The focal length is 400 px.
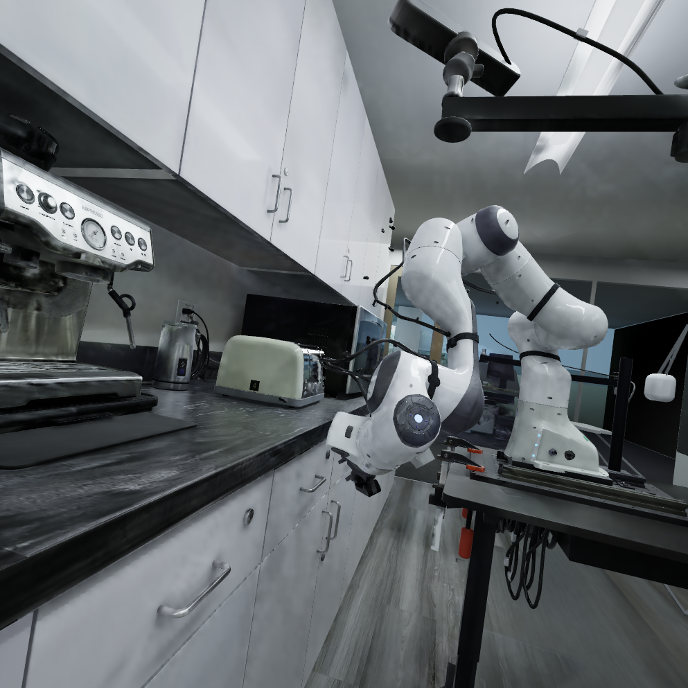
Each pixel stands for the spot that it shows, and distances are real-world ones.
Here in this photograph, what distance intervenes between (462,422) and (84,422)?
1.880 ft

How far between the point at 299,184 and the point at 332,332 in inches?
20.25

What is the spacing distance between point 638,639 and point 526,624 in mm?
483

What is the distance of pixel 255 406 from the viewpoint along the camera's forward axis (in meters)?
1.00

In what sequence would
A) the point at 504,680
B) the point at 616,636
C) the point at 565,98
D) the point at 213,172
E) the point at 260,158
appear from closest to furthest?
the point at 565,98 → the point at 213,172 → the point at 260,158 → the point at 504,680 → the point at 616,636

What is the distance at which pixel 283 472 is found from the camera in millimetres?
714

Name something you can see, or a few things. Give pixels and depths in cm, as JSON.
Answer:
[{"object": "robot desk", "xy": [623, 534], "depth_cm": 68.5}, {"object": "black mat", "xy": [24, 455], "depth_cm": 42.5}, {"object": "cabinet door", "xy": [297, 190], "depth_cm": 129.6}]

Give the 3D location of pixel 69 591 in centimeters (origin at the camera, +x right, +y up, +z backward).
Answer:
(-21.1, -19.0, -30.2)

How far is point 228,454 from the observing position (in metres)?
0.55

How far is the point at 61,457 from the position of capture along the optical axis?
0.44 m

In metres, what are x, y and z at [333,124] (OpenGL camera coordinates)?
(-0.041, 0.858, -1.546)

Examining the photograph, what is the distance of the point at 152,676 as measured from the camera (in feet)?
1.38

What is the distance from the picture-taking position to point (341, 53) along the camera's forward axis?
5.004 feet

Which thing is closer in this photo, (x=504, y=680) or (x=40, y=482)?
(x=40, y=482)

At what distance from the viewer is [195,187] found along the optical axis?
31.76 inches

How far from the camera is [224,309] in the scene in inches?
60.93

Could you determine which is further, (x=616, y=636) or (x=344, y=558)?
(x=616, y=636)

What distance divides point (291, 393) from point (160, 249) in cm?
59.3
